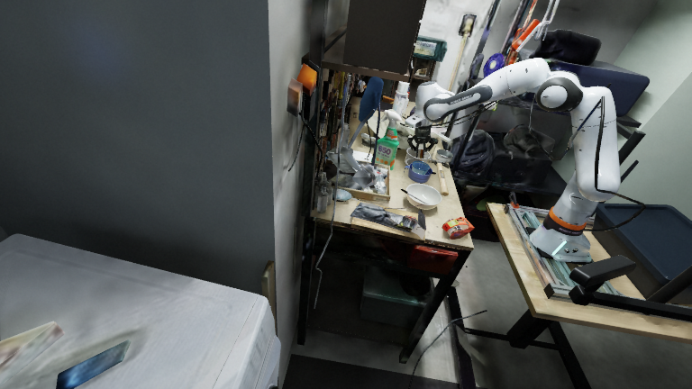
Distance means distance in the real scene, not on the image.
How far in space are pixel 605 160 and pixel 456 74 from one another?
149.2 centimetres

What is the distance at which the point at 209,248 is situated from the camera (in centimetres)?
84.2

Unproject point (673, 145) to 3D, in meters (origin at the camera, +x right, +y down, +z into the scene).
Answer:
(1.972, -0.296, 1.724)

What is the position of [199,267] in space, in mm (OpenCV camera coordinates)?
(-463, 232, 906)

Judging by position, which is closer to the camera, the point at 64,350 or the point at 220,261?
the point at 64,350

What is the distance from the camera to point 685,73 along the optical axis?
4.993 feet

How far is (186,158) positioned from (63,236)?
0.613 meters

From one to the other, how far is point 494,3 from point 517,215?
1.450m

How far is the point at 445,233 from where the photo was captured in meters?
1.049

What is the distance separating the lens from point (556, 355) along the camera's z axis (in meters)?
1.692

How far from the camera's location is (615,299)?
656 millimetres

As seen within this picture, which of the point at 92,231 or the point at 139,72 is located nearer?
the point at 139,72

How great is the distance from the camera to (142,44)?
1.719 ft

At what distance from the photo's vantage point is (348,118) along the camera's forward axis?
1.431 m

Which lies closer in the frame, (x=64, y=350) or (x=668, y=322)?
(x=64, y=350)

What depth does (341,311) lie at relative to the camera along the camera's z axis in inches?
61.01

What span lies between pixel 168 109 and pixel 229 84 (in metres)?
0.156
